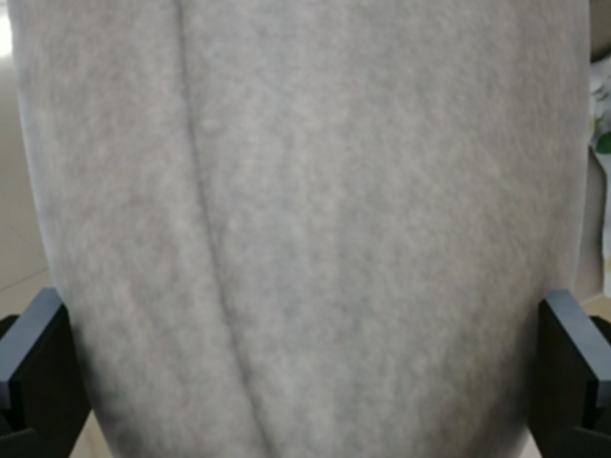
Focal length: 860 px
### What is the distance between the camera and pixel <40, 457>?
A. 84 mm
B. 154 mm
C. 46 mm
A.

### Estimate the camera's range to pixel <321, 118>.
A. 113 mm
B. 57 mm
A.

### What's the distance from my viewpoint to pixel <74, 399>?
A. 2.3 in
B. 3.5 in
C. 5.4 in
C.

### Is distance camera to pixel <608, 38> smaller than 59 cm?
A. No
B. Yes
A.

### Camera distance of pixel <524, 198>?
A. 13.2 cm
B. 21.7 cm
A.

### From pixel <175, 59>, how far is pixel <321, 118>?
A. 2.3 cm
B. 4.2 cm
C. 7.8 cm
A.

